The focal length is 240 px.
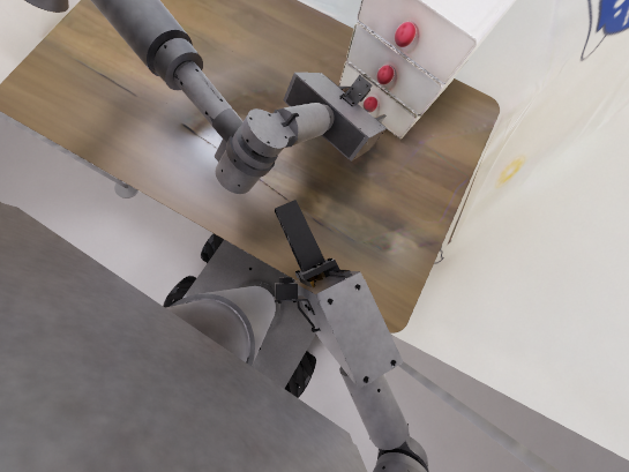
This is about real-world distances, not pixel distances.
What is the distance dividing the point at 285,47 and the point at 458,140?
457mm

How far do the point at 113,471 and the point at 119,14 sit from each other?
0.368 m

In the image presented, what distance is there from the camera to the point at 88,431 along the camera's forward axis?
0.061 metres

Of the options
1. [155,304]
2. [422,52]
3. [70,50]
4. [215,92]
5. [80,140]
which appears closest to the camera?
[155,304]

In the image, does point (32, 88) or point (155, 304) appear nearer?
point (155, 304)

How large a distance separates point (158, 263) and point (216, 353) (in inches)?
48.03

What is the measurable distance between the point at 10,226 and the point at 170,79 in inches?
8.47

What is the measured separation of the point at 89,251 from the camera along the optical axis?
3.645ft

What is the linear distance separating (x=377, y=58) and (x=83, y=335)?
541 millimetres

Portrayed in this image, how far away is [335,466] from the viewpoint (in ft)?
0.387

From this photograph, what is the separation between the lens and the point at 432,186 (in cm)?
54.1

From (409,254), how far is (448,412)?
110.5 centimetres

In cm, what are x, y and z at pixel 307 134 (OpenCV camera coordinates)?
(-1.1, -12.8, 30.3)

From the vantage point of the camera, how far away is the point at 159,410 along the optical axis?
8.2 cm

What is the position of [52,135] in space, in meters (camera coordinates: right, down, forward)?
(-0.554, -0.213, 0.470)

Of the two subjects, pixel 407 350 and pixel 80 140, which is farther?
pixel 407 350

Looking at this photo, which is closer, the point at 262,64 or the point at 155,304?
the point at 155,304

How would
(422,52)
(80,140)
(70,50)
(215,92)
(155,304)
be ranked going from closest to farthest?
1. (155,304)
2. (215,92)
3. (422,52)
4. (80,140)
5. (70,50)

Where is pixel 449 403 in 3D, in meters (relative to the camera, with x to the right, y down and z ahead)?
(0.258, 0.323, 0.488)

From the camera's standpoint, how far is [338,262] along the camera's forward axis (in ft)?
1.602

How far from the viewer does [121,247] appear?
3.711ft

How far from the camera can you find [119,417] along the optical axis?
0.231ft

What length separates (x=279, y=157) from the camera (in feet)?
1.692
